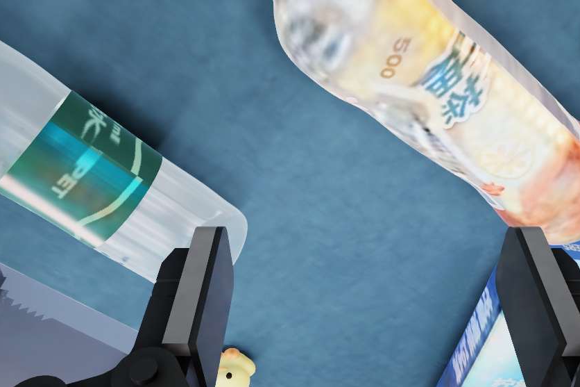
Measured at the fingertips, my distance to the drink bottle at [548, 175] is 15.3 cm.
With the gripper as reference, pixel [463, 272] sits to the right.
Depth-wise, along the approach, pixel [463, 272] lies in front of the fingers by 16.9 cm.
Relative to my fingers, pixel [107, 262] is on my left.
